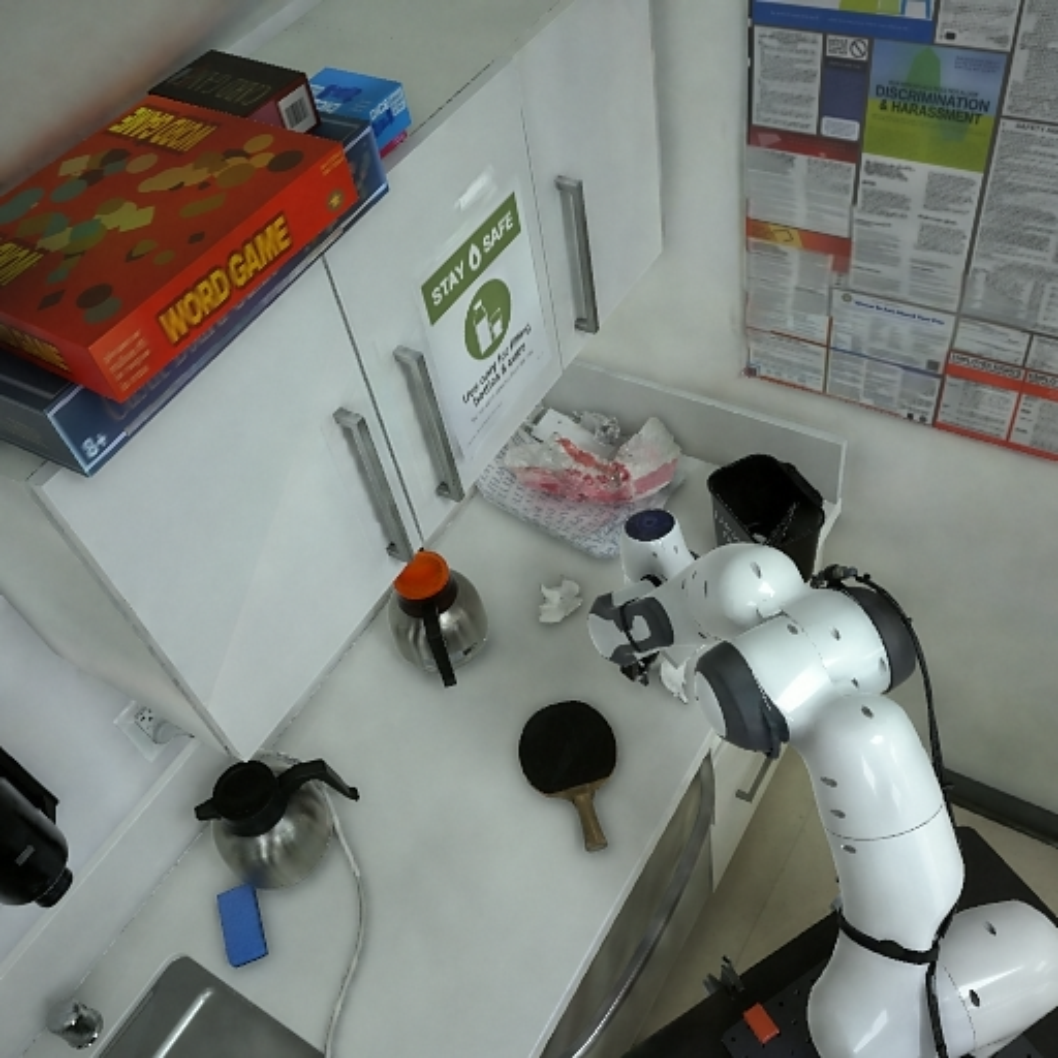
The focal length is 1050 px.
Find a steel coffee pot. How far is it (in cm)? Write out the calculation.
Position in the image: (434, 618)
Edges: (397, 648), (487, 613)
Span in pixels = √((487 − 397)² + (648 − 613)²) = 97 px
Real span ≈ 15.8 cm
Distance from the camera = focal length × real span ÷ span in pixels = 1050 × 15.8 ÷ 97 = 171.0 cm
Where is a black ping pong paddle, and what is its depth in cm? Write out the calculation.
Position in the image: (583, 759)
Edges: (524, 776), (609, 776)
Span in pixels = 609 − 524 = 85 px
Real span ≈ 12.9 cm
Distance from the camera = focal length × real span ÷ span in pixels = 1050 × 12.9 ÷ 85 = 159.4 cm
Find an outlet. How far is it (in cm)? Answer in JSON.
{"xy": [131, 716], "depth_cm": 143.7}
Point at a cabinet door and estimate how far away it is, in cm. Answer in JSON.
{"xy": [608, 158], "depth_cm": 139.6}
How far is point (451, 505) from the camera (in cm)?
134.9
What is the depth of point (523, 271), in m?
1.304
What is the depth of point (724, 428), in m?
1.884
